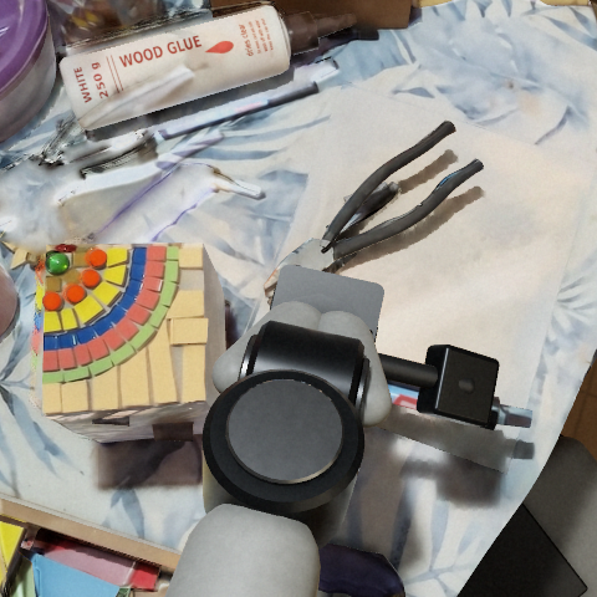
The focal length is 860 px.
Give me the direct distance from the dark grey pliers near <322, 258> to the yellow rectangular sheet near <1, 539>. Give it in mm.
=> 303 mm
What length does the white glue bottle near <111, 76> have? Give it in mm.
=> 251 mm
Before the grasp: does the white glue bottle near <111, 76> fit within a 40 mm grip aperture?
=> No
